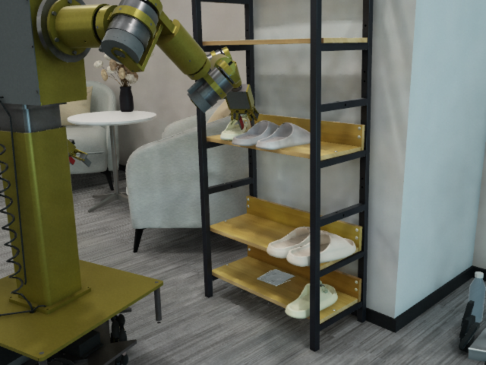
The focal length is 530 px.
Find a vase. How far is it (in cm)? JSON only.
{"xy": [127, 101], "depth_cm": 358.6}
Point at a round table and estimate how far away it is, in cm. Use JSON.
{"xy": [115, 115], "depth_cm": 341.2}
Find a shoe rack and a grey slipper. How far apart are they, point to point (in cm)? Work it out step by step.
Shoe rack: pixel (339, 140), depth ≈ 190.2 cm
Grey slipper: pixel (299, 137), depth ≈ 186.7 cm
Offset in the image plane ≈ 15.0 cm
Depth offset = 190.2 − 186.7 = 3.5 cm
Total distance = √(offset in the image plane² + depth offset²) = √(15.0² + 3.5²) = 15.4 cm
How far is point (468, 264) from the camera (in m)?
2.359
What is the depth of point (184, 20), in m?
3.572
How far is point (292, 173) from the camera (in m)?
2.180
